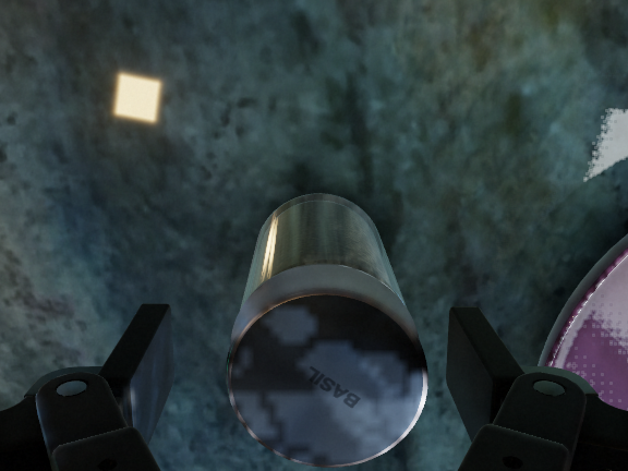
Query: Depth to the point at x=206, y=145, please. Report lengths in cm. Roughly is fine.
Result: Approx. 22 cm.
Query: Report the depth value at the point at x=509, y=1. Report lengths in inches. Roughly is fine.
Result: Approx. 8 in.
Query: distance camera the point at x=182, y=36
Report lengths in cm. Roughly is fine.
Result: Approx. 21 cm.
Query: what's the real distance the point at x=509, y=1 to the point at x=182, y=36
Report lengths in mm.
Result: Approx. 105 mm.
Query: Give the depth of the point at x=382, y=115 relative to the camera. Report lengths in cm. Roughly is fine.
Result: Approx. 21 cm.
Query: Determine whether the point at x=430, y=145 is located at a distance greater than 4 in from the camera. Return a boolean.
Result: True
